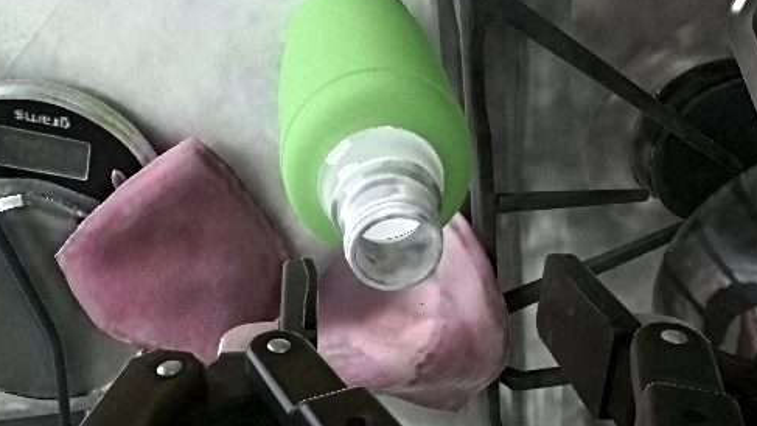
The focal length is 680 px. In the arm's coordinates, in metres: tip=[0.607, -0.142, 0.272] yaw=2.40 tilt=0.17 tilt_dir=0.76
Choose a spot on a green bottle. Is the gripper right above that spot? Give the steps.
Green bottle: at (375, 80)
Spot straight below the gripper: (360, 45)
Offset right in the image ≈ -0.007 m (measured parallel to the ground, though from here the point appears right of the landing spot)
Offset up in the image ≈ 0.029 m (measured parallel to the ground, though from here the point appears below the landing spot)
Image right, in the arm's axes = (cos(yaw), sin(yaw)) = (cos(2.40), sin(2.40)) = (-0.737, 0.675)
Image up, in the arm's axes = (-sin(yaw), cos(yaw)) = (-0.675, -0.737)
Move = offset right * image right + offset up * image up = -0.007 * (-0.737, 0.675) + 0.029 * (-0.675, -0.737) = (-0.014, -0.026) m
New position = tip + move = (0.607, -0.142) + (-0.014, -0.026) = (0.593, -0.168) m
Distance to move = sqrt((-0.014)^2 + (-0.026)^2) = 0.030 m
Lined up (within 0.02 m)? 0.030 >= 0.02, so no
